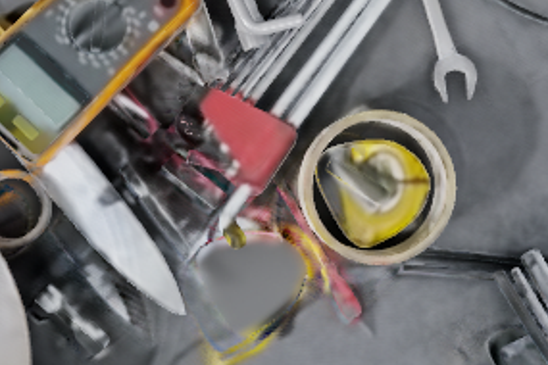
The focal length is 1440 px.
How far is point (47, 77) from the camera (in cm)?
83.9
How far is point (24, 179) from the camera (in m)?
0.851
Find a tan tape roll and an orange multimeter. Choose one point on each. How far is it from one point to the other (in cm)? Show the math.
Tan tape roll: pixel (429, 143), depth ≈ 85.6 cm
Orange multimeter: pixel (104, 8), depth ≈ 84.6 cm
Difference across the image ≈ 20.7 cm
Depth difference = 85.6 - 84.6 = 1.0 cm
Distance = sqrt(difference across the image^2 + depth difference^2) = sqrt(20.7^2 + 1.0^2) = 20.7 cm
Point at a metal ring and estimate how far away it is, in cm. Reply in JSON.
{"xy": [41, 191], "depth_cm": 85.1}
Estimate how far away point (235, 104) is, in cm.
87.0
